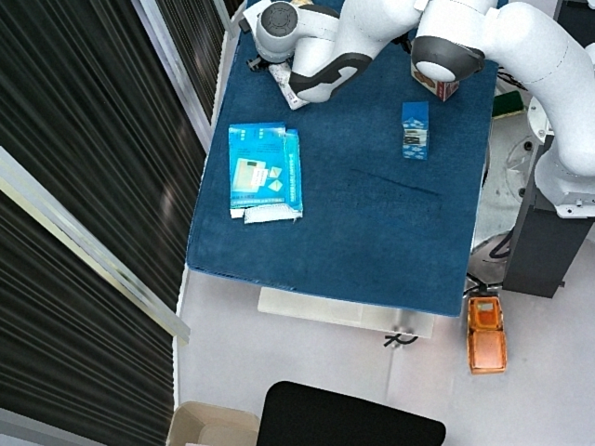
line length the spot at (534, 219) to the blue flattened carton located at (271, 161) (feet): 2
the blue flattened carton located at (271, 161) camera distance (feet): 7
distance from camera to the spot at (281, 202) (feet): 7
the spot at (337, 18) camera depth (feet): 6
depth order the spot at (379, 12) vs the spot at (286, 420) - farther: spot at (286, 420)
